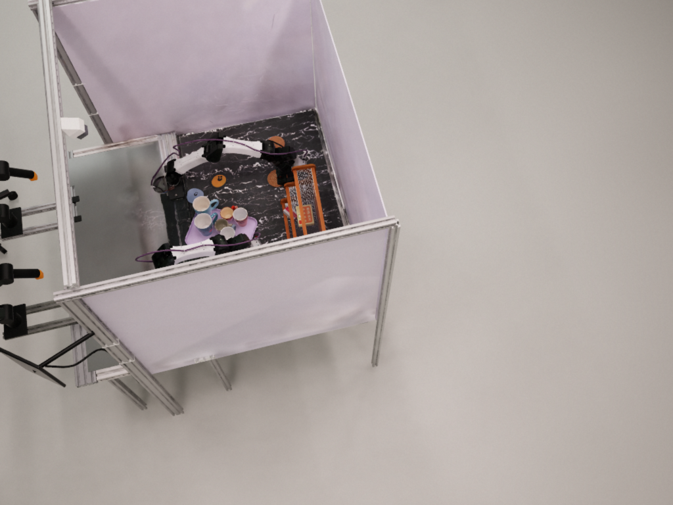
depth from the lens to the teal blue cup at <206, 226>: 3.39 meters
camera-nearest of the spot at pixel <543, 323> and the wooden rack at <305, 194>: the wooden rack at <305, 194>
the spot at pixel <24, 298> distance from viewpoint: 4.07 meters
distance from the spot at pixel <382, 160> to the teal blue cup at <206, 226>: 1.46 meters
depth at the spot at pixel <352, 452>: 3.70 meters
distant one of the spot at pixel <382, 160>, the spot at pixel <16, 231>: the spot at pixel <382, 160>
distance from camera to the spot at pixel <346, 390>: 3.83 meters
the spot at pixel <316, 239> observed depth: 2.31 meters
